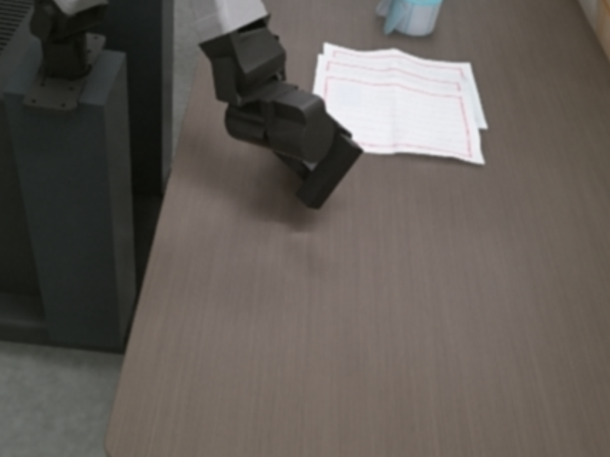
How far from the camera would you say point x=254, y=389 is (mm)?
approx. 707 millimeters
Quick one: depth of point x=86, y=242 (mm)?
approx. 1195 millimeters
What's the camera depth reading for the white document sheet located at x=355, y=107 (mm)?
approx. 1050 millimeters
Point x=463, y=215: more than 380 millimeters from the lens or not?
yes
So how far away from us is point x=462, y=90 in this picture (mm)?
approx. 1132 millimeters
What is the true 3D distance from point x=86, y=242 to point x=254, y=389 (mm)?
approx. 599 millimeters
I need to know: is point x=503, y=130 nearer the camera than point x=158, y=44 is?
yes
